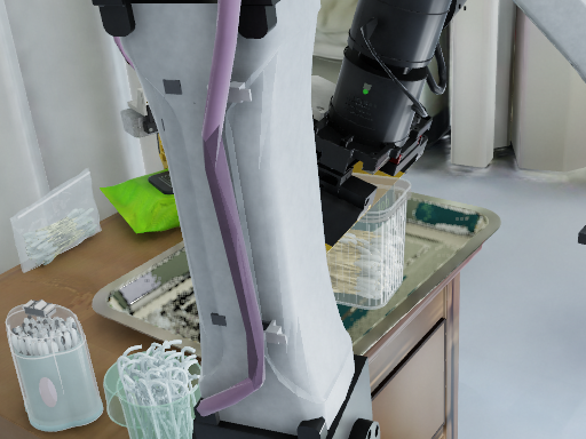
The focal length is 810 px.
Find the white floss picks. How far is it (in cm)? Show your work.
Position in the image: (156, 361)
Edges: (121, 379), (187, 369)
Apparent span = √((187 - 121)² + (379 - 369)²) = 67 px
Actual span ≈ 4.7 cm
Depth = focal length × actual span / apparent span = 810 × 4.7 / 67 = 56.8 cm
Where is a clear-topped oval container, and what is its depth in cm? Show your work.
Position in the image: (50, 330)
Edges: (37, 300), (68, 422)
Apparent span = √((68 - 37)² + (422 - 300)²) = 126 px
Actual span ≈ 9.8 cm
Depth = focal length × actual span / apparent span = 810 × 9.8 / 126 = 63.0 cm
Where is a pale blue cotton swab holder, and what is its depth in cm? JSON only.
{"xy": [58, 428], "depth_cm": 61.2}
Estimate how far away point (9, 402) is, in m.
0.651
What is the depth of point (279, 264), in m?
0.313
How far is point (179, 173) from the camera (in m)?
0.305
